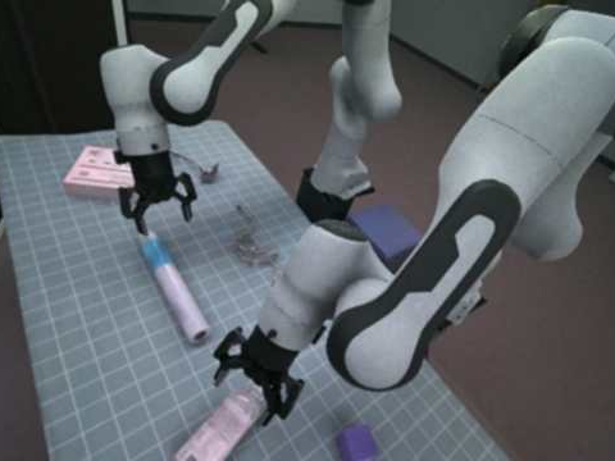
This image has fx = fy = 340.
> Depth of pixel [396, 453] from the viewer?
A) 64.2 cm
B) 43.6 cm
A
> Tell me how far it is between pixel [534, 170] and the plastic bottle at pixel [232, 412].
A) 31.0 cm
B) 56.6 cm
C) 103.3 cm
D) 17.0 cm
B
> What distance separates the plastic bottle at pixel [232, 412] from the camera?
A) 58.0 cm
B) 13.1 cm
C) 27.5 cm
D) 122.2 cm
A
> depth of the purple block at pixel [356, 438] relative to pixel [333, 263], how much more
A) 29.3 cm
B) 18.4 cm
B
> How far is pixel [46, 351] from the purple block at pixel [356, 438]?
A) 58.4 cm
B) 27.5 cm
A
